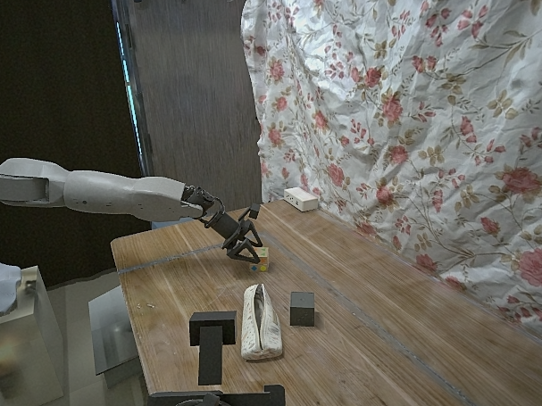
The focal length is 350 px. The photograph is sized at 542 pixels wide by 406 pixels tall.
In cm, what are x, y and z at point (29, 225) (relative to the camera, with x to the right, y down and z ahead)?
(-146.8, 13.6, 209.6)

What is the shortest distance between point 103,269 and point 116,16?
5.346ft

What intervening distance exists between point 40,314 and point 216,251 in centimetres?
101.0

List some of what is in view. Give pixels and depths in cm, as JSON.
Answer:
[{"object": "white power socket box", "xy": [300, 200], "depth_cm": 130.5}, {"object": "pen bag", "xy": [261, 314], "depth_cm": 80.5}, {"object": "dark grey block", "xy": [304, 319], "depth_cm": 76.1}]

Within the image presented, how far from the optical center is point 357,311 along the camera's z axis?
0.808 meters

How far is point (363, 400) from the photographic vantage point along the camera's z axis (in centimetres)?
60.4

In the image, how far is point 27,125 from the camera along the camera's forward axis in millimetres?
1932

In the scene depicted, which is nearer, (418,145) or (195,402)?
(195,402)

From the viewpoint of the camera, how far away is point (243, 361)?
0.683 metres

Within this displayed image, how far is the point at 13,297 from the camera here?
140.5 cm

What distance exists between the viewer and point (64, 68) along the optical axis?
193.2 cm

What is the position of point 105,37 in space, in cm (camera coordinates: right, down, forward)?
(-94.3, -94.8, 198.1)

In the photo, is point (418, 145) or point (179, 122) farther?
point (179, 122)

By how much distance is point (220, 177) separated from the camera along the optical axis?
270.6cm

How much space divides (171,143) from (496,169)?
6.861 ft

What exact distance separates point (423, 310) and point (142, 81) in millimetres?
2084

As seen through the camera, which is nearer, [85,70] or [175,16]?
[85,70]

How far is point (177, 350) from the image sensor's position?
713mm
